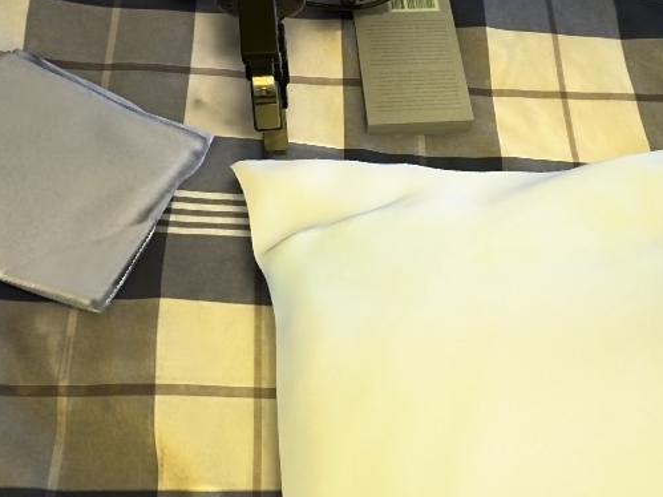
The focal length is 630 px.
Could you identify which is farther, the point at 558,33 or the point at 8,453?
the point at 558,33

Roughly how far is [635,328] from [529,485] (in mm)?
149

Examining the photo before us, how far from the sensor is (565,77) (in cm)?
65.5

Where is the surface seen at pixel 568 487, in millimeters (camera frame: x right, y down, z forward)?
(156, 157, 399)

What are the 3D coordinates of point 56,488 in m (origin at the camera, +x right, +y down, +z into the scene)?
(-0.201, 0.177, 0.477)

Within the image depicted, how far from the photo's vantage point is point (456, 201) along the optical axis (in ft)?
1.654

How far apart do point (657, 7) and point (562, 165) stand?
0.250 metres

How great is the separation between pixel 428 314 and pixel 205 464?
20.3 centimetres

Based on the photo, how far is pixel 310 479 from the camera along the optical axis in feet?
1.375

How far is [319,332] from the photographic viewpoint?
1.490ft

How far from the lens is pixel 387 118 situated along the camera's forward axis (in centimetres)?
61.0

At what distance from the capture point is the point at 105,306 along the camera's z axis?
525mm

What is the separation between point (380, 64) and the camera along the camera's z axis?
63.8 cm

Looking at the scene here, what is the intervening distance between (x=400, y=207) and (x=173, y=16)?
1.110ft

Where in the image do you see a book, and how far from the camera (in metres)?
(412, 71), 0.635 metres

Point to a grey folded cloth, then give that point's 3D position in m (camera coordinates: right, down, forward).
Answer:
[1,145], at (-0.276, -0.086, 0.564)

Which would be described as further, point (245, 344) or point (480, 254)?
point (245, 344)

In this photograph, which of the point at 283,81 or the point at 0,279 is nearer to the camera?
the point at 0,279

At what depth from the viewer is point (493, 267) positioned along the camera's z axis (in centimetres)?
47.8
